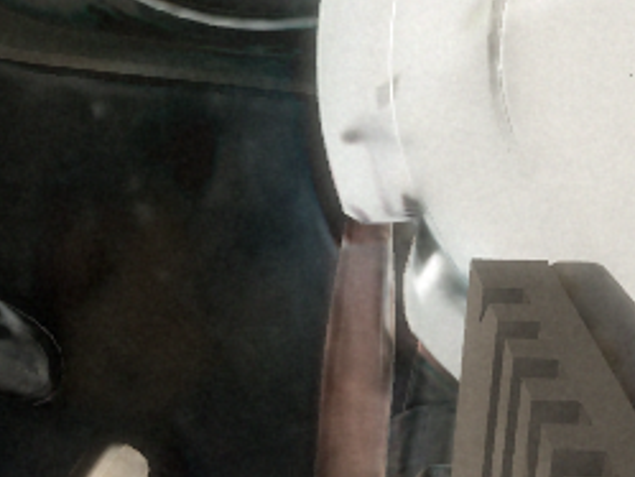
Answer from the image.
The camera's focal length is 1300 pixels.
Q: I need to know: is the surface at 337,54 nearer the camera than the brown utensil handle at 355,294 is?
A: yes
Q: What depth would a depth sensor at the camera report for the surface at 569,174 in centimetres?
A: about 37.6 centimetres
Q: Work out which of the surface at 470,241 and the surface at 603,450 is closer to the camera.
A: the surface at 603,450
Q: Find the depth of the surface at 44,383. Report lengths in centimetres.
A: about 42.0 centimetres
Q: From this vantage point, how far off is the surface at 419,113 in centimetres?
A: about 35.6 centimetres
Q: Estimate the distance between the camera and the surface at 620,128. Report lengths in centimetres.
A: about 37.1 centimetres
